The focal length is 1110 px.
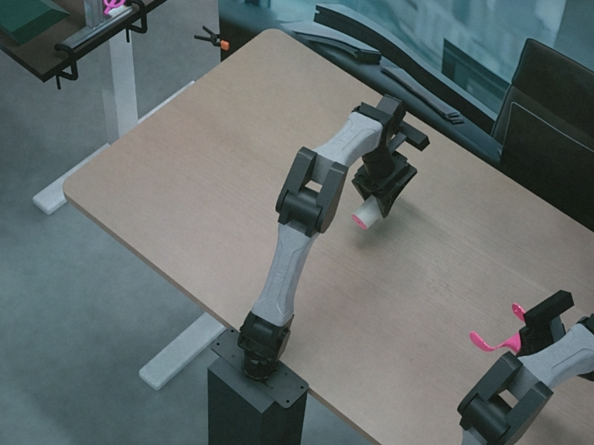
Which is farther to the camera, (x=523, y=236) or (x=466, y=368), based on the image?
(x=523, y=236)

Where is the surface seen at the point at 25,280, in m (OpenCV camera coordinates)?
(-0.750, 0.159, 3.074)

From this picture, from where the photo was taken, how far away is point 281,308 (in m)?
1.980

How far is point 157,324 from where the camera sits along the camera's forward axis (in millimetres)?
3012

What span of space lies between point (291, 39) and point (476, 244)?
0.702m

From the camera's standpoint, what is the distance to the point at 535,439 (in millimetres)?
2052

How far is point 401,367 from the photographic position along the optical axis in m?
2.127

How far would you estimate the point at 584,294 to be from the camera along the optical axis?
7.394 feet

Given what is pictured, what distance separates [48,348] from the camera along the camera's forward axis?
2.948m

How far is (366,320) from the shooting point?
2186 millimetres

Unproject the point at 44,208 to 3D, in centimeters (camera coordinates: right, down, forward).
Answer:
(-72.4, -4.1, 318.5)

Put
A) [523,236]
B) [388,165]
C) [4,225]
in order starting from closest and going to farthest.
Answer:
[388,165] < [523,236] < [4,225]

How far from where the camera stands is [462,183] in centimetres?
241.1

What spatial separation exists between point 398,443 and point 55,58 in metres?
1.205

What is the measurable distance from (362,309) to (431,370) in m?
0.185

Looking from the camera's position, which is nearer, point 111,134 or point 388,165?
point 388,165

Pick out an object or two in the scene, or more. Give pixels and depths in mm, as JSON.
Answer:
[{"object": "white cylindrical roll", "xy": [362, 219], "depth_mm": 2223}, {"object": "pink lint roller handle", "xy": [480, 344], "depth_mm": 2005}]

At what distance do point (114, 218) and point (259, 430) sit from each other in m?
0.541
